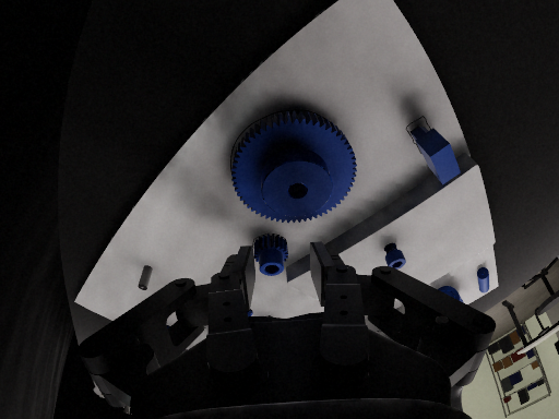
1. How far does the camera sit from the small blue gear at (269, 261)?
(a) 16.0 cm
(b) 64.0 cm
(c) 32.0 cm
(a) 16.0 cm
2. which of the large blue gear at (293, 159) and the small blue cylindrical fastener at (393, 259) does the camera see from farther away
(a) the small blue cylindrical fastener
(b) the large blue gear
(a) the small blue cylindrical fastener
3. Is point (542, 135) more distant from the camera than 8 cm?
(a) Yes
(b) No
(a) Yes
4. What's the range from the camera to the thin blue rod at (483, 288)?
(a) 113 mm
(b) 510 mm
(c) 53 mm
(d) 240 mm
(d) 240 mm
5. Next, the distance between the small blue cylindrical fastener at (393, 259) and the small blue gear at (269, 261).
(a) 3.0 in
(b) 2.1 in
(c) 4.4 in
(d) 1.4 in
(a) 3.0 in
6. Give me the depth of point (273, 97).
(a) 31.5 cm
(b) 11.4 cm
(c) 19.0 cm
(b) 11.4 cm
